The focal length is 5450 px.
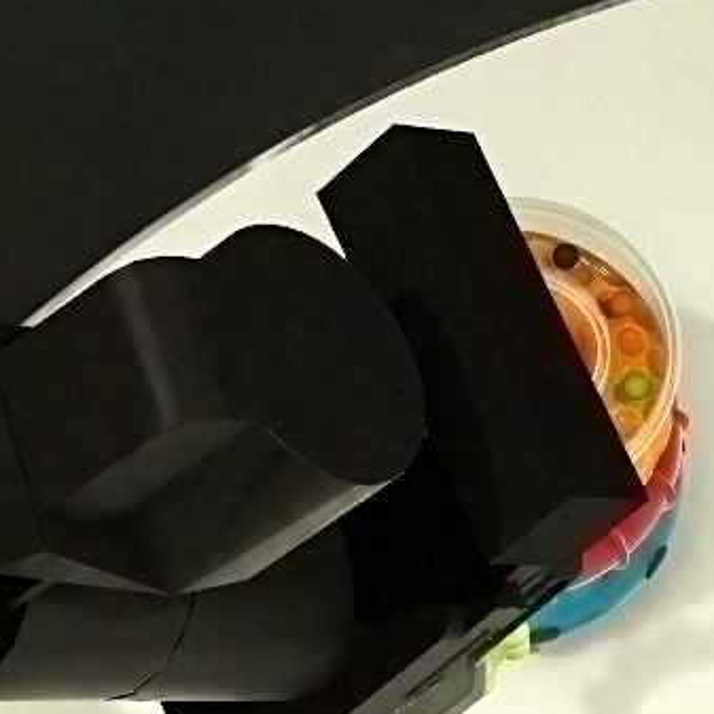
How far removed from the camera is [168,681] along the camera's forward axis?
1.120 metres

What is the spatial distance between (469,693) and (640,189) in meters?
0.283

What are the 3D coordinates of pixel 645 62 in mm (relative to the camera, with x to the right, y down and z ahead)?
(80, -82, 1515)

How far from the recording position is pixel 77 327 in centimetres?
104.1

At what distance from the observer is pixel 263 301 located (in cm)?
105.0

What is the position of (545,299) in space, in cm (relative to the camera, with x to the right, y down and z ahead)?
(3.8, -1.2, 111.0)

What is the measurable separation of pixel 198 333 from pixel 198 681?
119 mm

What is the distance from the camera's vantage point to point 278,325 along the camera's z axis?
3.445 ft

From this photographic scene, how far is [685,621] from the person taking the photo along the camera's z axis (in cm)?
144.8

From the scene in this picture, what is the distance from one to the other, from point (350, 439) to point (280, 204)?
0.453 m

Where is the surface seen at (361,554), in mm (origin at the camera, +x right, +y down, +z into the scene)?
(1, 41, 1145)

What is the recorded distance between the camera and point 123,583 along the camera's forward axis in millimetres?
1061

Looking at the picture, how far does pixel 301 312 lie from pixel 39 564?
2.78 inches

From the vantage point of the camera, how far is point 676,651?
1.445 meters

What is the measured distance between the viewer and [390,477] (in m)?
1.052

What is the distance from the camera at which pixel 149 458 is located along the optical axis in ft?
3.389

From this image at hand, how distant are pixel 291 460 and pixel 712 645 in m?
0.427
